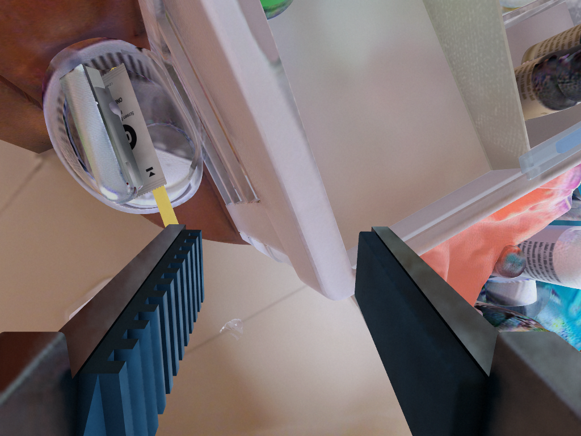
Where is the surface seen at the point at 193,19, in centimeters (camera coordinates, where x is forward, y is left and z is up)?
(13.2, 3.2, 6.6)

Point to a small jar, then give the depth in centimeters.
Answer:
(508, 265), 30.5 centimeters

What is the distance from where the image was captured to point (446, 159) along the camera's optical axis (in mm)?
182

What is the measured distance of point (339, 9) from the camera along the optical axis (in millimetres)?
168

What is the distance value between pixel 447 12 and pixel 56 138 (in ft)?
0.87

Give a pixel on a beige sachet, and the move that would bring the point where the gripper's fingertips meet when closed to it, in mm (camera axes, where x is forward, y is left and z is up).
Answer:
(125, 97), offset (207, 121, 100)

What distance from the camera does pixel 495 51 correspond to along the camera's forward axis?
0.514ft

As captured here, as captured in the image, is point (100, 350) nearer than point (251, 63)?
Yes

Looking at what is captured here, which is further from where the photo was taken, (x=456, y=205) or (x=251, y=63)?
(x=456, y=205)

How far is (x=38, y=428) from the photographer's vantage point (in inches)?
1.27

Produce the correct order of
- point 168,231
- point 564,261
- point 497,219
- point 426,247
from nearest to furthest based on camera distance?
1. point 168,231
2. point 426,247
3. point 497,219
4. point 564,261

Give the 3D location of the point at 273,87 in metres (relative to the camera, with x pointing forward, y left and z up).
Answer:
(0.115, 0.005, 0.038)

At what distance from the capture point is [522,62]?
0.19 metres

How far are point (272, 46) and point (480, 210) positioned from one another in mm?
105

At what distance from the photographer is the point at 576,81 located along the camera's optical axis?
142 mm

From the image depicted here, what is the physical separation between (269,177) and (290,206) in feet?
0.05

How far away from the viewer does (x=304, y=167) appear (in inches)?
4.89

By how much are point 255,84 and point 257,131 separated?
0.048 ft

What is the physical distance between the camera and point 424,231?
0.498ft
